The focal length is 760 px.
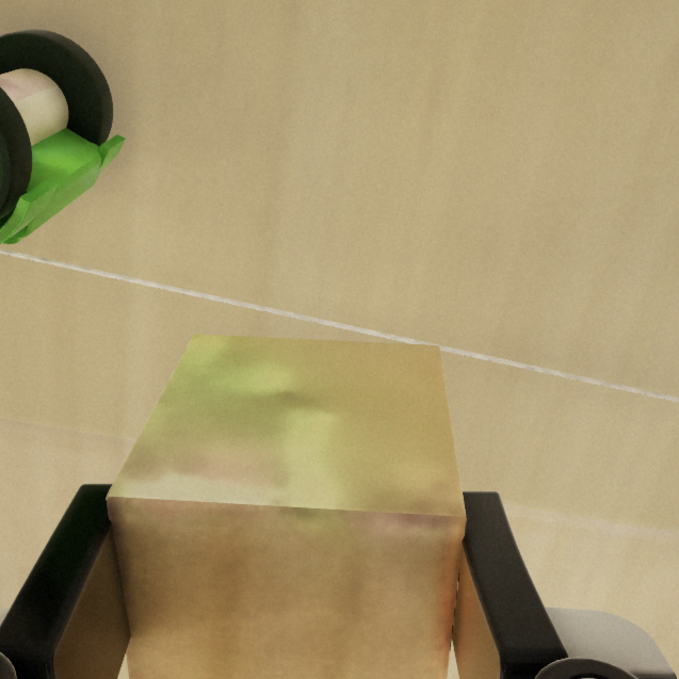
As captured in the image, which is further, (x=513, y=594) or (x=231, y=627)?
(x=231, y=627)

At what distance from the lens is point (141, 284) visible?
0.607 feet

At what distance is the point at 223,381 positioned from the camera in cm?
12.9

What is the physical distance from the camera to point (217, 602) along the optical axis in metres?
0.107

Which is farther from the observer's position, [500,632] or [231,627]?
[231,627]

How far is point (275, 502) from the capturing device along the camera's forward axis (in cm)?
10.0

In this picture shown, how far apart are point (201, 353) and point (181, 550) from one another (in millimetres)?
44

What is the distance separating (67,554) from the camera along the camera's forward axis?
0.094m

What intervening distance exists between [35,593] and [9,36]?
11.5cm

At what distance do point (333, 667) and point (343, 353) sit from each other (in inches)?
2.12

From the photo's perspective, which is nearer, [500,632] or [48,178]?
[500,632]

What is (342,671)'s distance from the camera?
111mm

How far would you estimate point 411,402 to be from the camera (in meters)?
0.125

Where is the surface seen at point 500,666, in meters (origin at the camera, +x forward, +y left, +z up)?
(0.078, -0.016, -0.033)

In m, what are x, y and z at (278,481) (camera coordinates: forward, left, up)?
(0.104, 0.008, -0.019)

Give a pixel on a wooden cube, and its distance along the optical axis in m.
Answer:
(327,594), 0.105 m

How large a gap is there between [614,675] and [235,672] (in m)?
0.060

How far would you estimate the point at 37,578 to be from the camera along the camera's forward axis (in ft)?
0.292
